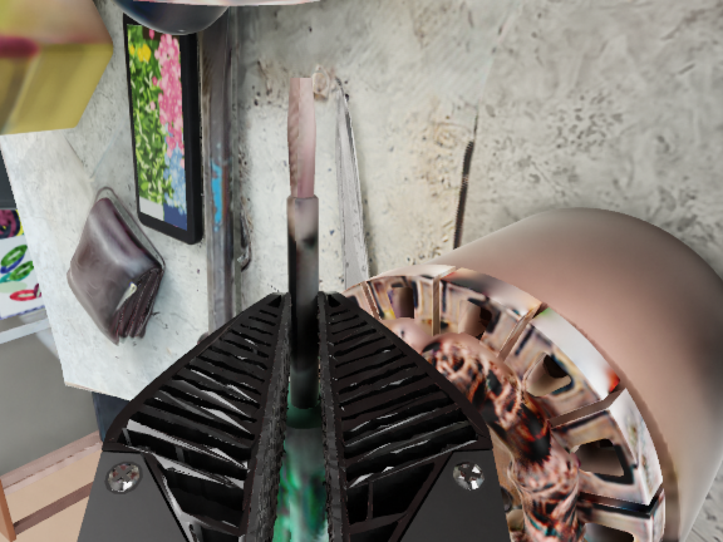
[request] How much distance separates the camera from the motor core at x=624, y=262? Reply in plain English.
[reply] Somewhere near 225 mm.
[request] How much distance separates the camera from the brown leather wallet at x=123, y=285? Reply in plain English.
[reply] Somewhere near 521 mm.
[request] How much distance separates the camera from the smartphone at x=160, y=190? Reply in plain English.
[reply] Somewhere near 475 mm.
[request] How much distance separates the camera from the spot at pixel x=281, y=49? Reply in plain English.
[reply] Somewhere near 372 mm.
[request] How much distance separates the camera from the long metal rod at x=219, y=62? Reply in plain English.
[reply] Somewhere near 388 mm.
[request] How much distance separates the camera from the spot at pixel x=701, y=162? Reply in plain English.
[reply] Somewhere near 250 mm.
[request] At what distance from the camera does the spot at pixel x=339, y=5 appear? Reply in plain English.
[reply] 337 mm from the camera.
